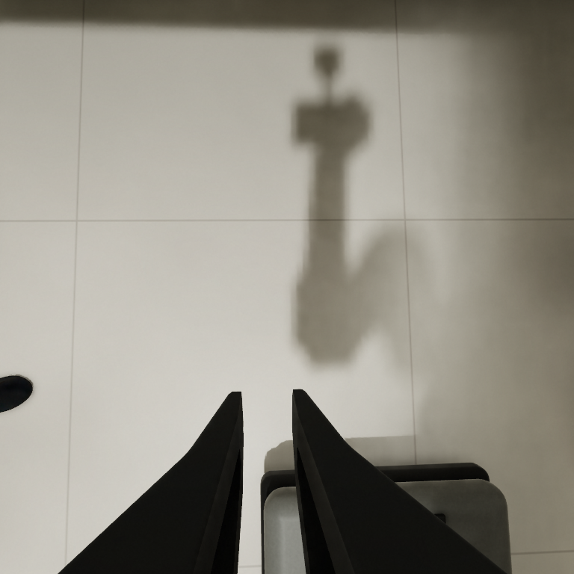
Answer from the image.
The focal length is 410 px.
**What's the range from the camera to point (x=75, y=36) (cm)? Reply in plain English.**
Along the camera's viewing axis, point (x=75, y=36) is 102.9 cm out.

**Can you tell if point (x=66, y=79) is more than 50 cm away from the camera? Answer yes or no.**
Yes

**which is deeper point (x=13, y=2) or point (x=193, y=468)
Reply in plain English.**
Comparing point (x=13, y=2) with point (x=193, y=468), the object at greater depth is point (x=13, y=2).

